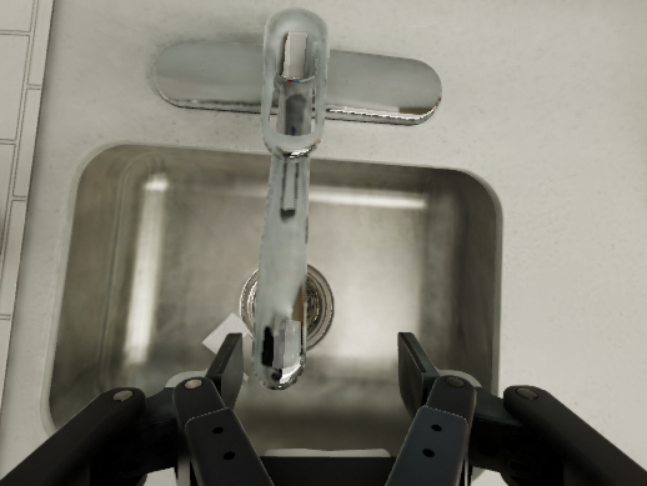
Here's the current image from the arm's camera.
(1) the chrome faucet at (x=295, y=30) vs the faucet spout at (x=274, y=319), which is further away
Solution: chrome faucet
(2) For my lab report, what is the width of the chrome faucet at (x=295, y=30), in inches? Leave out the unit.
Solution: 1.4
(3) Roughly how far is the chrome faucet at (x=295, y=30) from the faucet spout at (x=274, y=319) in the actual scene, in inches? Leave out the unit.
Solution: 6.7
